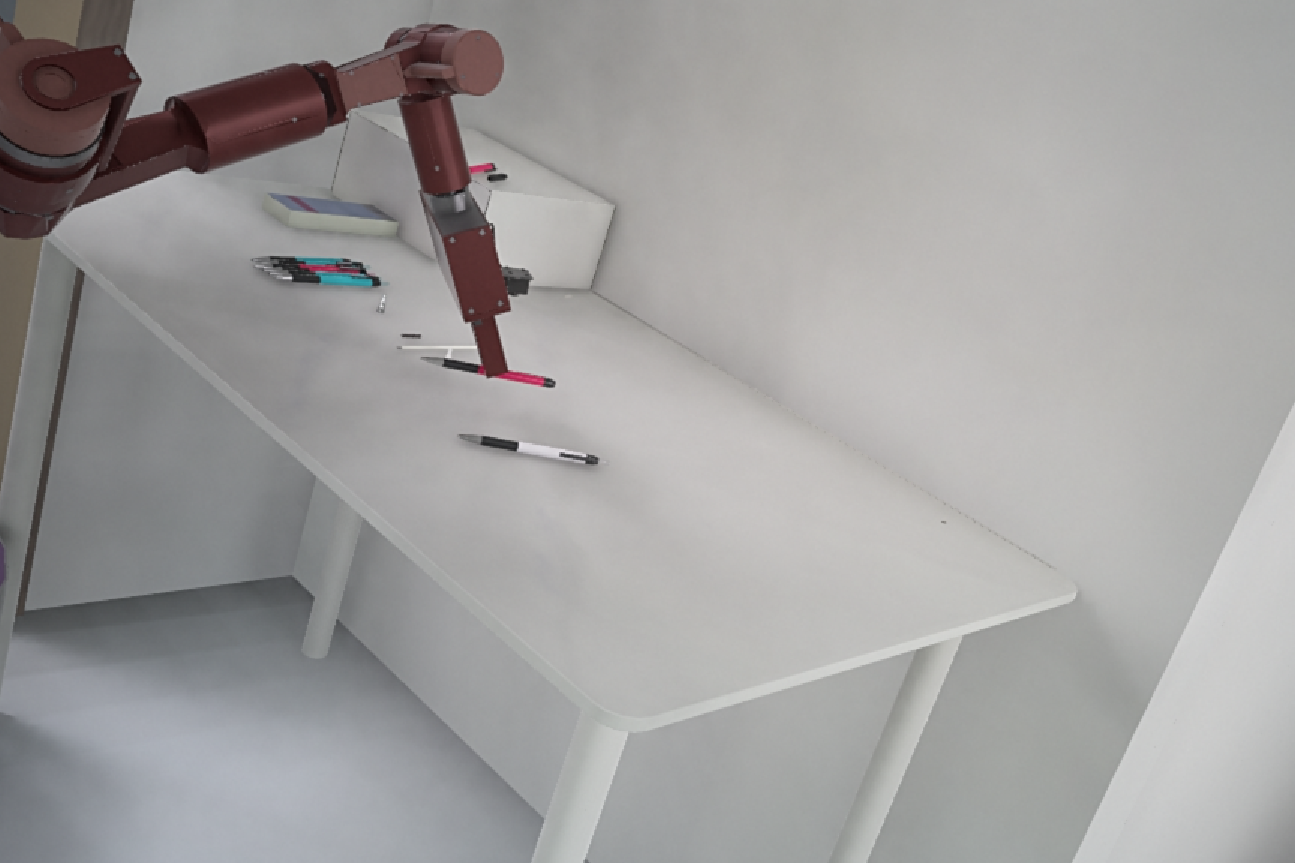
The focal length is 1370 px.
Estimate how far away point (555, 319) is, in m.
1.711
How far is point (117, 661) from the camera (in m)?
2.012
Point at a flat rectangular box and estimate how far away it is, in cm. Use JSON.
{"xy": [375, 222], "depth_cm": 178.5}
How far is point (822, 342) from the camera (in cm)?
164.7
